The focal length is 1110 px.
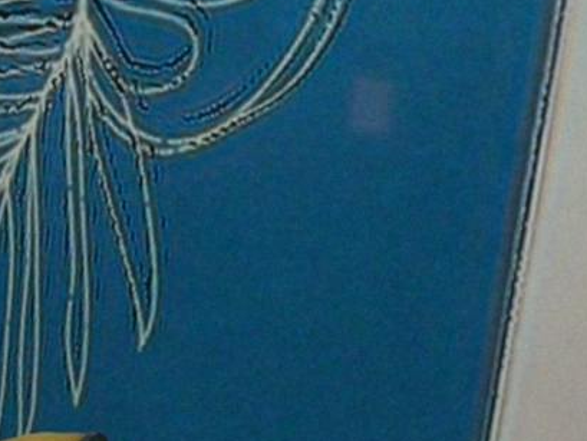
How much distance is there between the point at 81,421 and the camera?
0.438 meters

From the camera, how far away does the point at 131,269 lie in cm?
41.9

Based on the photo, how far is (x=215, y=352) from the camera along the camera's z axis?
40.5 centimetres

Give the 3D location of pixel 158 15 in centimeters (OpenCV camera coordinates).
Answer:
(-4.8, -7.4, 40.0)

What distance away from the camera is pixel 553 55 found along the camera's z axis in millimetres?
333

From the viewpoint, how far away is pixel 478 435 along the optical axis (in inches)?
14.16

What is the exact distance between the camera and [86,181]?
42.4 cm

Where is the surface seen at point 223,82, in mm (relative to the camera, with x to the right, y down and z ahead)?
(-24, -49, 391)

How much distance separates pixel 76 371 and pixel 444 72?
7.37 inches

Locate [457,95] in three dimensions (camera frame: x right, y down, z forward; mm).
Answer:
(52, -40, 349)

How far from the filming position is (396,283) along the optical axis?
1.205ft

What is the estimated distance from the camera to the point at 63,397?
1.446ft

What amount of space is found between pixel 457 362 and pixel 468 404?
0.014 meters

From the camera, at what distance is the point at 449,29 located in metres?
0.348
